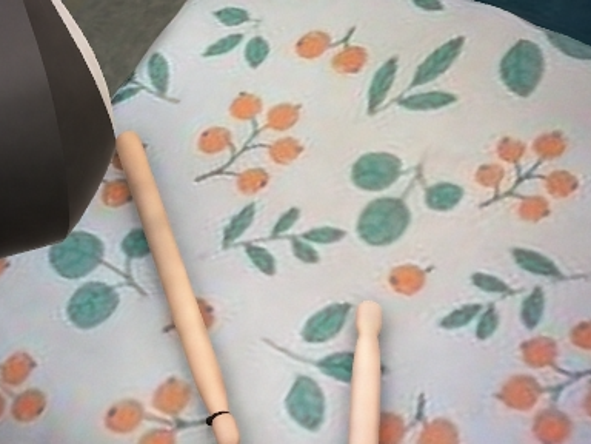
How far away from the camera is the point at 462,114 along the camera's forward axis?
37.10 inches

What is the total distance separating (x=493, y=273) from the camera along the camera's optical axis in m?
0.872

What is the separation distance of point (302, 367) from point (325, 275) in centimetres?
6.3

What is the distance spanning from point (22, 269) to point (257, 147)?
0.541 ft

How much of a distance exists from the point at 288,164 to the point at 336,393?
0.166 m

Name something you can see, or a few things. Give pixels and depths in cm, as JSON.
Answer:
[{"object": "wooden stick", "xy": [225, 430], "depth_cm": 81.8}]

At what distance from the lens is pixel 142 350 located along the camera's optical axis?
87.2 cm

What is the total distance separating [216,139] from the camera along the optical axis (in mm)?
957

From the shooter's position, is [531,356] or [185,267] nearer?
[531,356]

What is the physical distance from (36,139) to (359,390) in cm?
39.0

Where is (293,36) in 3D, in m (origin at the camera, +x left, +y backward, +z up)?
(0.002, -0.999, 0.123)

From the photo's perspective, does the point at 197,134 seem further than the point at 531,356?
Yes

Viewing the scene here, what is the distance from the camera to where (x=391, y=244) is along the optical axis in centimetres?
89.3

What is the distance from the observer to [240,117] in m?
0.964

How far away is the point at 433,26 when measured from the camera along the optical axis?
98.8 centimetres

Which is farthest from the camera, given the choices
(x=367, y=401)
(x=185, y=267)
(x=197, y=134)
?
(x=197, y=134)

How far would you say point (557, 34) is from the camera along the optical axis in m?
0.970

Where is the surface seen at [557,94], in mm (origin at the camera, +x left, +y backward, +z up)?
(-164, -942, 79)
